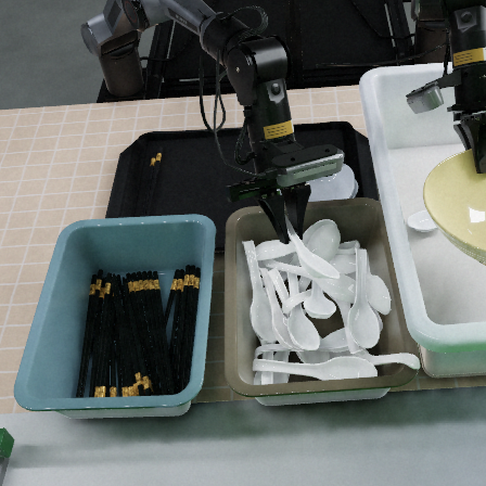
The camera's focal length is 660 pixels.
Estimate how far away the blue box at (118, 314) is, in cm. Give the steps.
True size ~ 22.9 cm
Endpoints: (37, 307), (209, 322)
Size in pixels = sqrt((209 - 37)**2 + (322 - 307)**2) = 173 px
Depth = focal length * true size / size in pixels = 660 * 22.9 / 173 = 87.4 cm
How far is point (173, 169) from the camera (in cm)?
114.3
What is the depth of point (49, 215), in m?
1.100
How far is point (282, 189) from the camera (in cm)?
87.8
